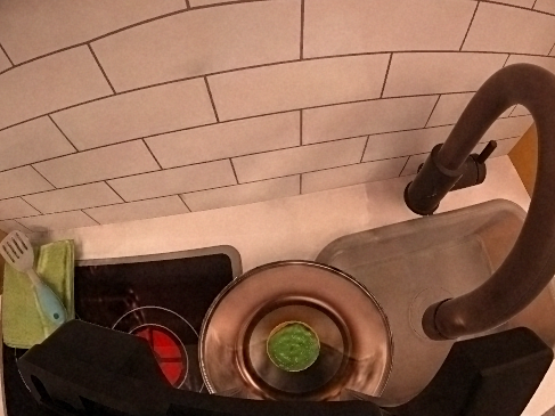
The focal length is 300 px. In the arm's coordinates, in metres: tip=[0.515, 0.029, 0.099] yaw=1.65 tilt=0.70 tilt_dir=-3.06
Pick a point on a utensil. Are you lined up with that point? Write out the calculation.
Utensil: at (27, 258)
Going straight down, the gripper lands at: (293, 378)
Error right in the picture: about -0.263 m
Error up in the picture: about 0.060 m
Picture right, in the arm's axes = (cos(yaw), sin(yaw)) = (cos(1.65), sin(1.65)) = (-0.079, 0.997)
Picture up, in the arm's axes = (-sin(yaw), cos(yaw)) = (-0.997, -0.079)
Move = error right * picture right + error up * picture up = -0.263 * (-0.079, 0.997) + 0.060 * (-0.997, -0.079) = (-0.039, -0.267) m
Target = tip + move = (0.515, 0.029) + (-0.039, -0.267) = (0.476, -0.238) m
Distance to move = sqrt((-0.039)^2 + (-0.267)^2) = 0.270 m
Lined up (within 0.02 m)? 0.270 >= 0.02, so no
